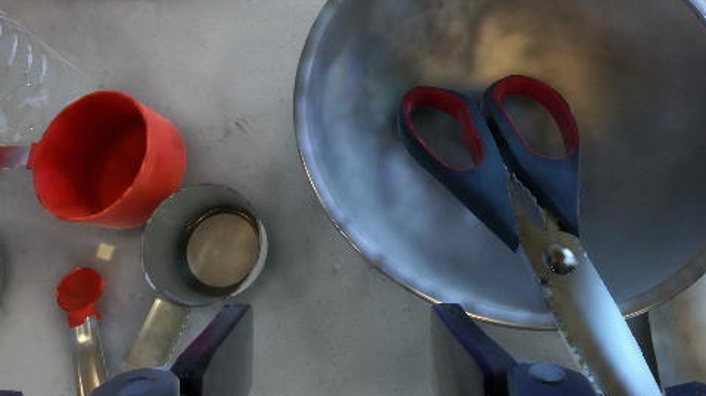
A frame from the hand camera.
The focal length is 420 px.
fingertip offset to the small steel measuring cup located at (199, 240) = 8.2 cm to the left / 0.1 cm up / 13.9 cm forward
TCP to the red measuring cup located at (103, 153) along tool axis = 15.4 cm
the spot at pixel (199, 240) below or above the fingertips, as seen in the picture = above
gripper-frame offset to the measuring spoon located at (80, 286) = 14.7 cm to the left / 2.4 cm down / 13.2 cm forward
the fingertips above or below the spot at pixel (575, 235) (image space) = below
